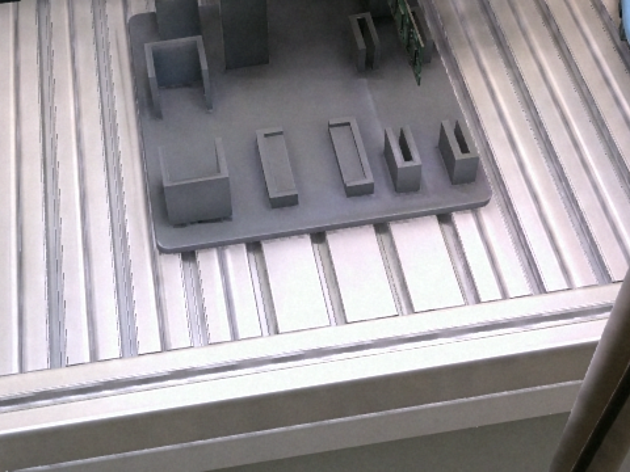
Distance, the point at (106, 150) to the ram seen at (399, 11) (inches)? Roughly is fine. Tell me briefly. Approximately 9 inches.
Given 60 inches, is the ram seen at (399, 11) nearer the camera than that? yes
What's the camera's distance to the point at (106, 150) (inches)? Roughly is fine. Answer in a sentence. The point at (106, 150) sits about 28 inches away.
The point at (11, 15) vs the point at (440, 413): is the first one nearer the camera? no
